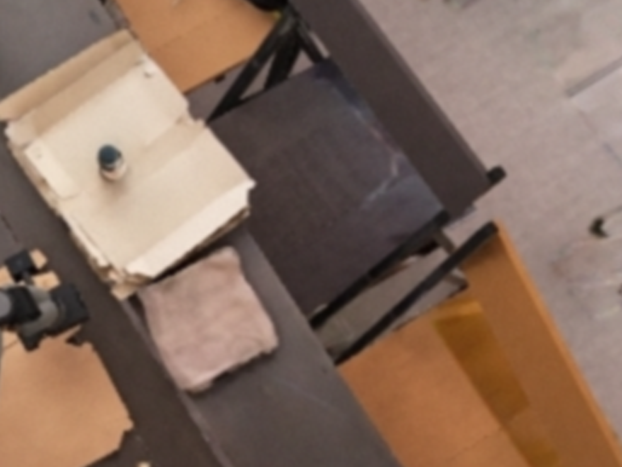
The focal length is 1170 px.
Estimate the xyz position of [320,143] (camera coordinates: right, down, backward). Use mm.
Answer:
(19, -175, -2300)

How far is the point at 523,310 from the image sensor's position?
1.806 meters

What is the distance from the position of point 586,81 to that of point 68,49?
4.243 feet

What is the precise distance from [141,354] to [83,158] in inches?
13.74

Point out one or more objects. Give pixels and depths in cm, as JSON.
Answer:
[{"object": "flattened cardboard box", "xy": [13, 107], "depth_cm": 200.2}, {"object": "chair", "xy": [470, 400], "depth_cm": 217.0}, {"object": "beige folded towel", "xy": [206, 344], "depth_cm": 192.1}]

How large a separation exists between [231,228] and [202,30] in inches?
21.23

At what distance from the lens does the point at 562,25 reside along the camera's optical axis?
2.815 metres

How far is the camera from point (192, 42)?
2.335 m

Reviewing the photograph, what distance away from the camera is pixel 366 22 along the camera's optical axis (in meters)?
1.915

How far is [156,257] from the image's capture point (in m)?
1.943

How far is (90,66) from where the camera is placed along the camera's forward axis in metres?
2.030

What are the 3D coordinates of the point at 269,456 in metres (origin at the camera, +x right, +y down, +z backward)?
(-0.067, 0.363, -1.898)

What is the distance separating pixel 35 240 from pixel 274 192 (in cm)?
50.2

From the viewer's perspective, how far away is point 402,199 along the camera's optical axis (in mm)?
2273

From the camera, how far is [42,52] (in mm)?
2065
